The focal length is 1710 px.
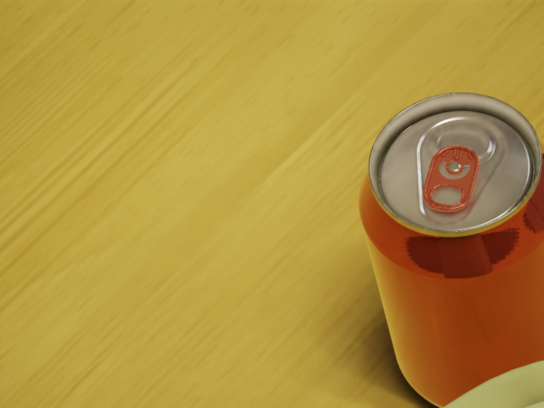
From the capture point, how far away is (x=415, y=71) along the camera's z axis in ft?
2.278

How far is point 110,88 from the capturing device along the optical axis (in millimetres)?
720

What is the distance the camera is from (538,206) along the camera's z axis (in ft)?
1.700

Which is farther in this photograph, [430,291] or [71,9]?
[71,9]

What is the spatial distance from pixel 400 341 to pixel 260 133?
0.474ft

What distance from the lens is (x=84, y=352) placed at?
2.121 ft

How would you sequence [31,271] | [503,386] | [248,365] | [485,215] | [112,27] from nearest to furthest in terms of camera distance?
[503,386]
[485,215]
[248,365]
[31,271]
[112,27]

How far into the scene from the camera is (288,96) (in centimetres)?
69.9

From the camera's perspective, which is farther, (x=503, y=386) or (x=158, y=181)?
(x=158, y=181)

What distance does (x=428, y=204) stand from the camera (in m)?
0.520

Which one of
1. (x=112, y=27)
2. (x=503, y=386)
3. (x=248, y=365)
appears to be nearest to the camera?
(x=503, y=386)

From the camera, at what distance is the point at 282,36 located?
2.357 feet

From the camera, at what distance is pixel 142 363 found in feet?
2.096

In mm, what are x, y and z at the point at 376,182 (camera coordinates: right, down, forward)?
(33, -7, 531)

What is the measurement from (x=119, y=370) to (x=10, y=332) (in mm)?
49

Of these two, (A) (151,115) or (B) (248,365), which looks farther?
(A) (151,115)

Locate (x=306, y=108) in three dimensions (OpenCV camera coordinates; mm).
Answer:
(14, -39, 694)

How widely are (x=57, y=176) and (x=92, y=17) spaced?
0.085 m

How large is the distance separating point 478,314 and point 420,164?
2.00 inches

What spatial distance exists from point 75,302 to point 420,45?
0.578 feet

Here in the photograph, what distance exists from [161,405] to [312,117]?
0.138m

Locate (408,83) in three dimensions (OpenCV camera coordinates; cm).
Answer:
(5.5, -4.9, 69.1)

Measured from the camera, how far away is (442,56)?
0.696m
